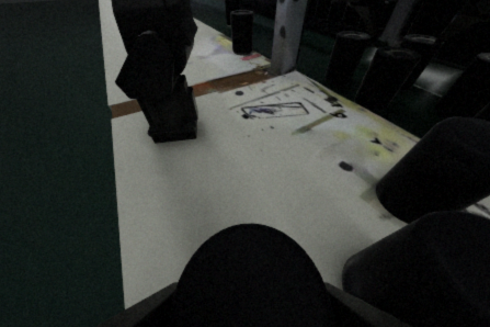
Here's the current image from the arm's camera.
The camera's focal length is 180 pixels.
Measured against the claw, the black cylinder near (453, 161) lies right.
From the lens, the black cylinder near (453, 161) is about 13.0 centimetres away.
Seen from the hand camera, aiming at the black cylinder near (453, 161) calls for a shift up.
